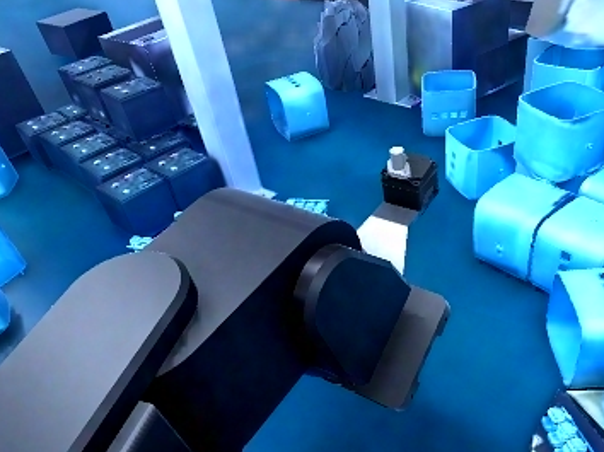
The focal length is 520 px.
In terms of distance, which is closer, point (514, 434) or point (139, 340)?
point (139, 340)

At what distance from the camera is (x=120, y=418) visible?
5.60 inches

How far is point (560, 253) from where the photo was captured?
42.7 centimetres

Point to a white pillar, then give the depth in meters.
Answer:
(183, 16), 0.582 meters

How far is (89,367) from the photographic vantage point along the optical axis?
15.0cm

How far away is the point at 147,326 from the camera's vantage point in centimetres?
15.7

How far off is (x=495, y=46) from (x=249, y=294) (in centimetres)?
76.1

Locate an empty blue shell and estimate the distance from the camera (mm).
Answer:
(603, 299), 353 mm

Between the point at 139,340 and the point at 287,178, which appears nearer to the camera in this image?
the point at 139,340

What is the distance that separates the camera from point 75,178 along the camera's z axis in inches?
31.89

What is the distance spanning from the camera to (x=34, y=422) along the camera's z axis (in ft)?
0.457

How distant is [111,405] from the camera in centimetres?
14.0

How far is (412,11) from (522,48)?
0.192m

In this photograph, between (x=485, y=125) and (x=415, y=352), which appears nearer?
(x=415, y=352)

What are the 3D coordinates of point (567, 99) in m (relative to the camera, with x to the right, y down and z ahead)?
(0.281, -0.133, 0.542)

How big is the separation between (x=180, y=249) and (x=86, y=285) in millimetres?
35

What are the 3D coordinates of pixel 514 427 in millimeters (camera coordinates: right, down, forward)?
(161, 152, 364)

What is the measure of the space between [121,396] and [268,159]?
662 millimetres

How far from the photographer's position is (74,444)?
0.131 m
